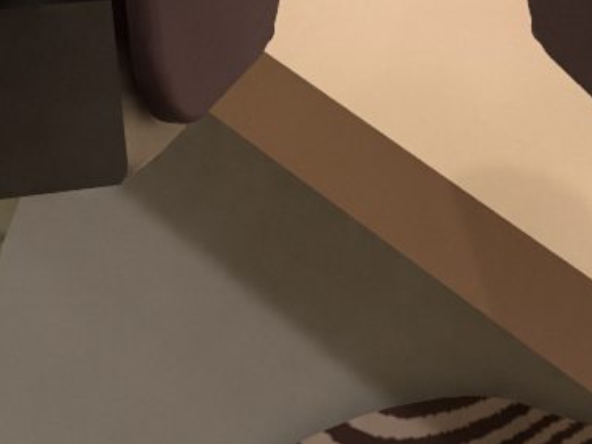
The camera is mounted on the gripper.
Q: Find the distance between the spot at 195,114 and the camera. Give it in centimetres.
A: The depth is 12.1cm.
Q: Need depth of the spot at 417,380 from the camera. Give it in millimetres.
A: Roughly 403mm.
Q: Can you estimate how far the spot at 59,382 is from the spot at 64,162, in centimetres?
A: Straight line: 30.3cm.
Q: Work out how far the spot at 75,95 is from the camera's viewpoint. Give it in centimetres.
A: Roughly 11.2cm from the viewpoint.
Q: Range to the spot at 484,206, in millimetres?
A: About 191mm from the camera.
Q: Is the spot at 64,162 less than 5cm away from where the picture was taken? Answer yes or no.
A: no
